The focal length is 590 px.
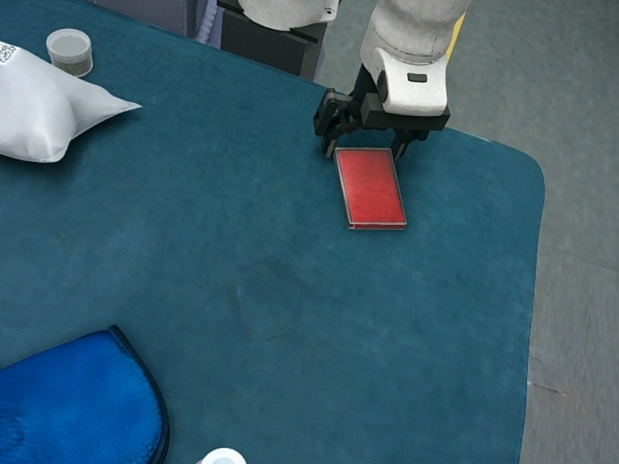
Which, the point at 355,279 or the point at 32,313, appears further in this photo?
the point at 355,279

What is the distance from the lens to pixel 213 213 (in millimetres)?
703

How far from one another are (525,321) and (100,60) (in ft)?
2.144

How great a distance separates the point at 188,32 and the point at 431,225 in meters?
0.579

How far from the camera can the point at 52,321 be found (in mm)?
596

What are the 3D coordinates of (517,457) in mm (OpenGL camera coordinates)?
(214, -233, -606)

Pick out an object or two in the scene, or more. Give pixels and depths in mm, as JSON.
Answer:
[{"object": "white zip bag", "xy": [36, 120], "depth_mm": 634}, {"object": "red box", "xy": [353, 228], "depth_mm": 726}]

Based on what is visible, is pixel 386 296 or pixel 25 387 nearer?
pixel 25 387

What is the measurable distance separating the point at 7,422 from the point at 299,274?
0.324 metres

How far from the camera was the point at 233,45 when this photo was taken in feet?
3.144

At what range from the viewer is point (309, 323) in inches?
25.46

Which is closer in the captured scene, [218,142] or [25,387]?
[25,387]

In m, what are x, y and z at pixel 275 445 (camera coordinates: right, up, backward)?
(-0.033, -0.207, -0.569)

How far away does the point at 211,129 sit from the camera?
0.776 m

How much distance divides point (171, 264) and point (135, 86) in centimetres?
28.2

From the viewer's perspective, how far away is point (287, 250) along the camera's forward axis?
27.29 inches

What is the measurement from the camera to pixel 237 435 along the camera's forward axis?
567 millimetres

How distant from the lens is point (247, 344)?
62.0 centimetres
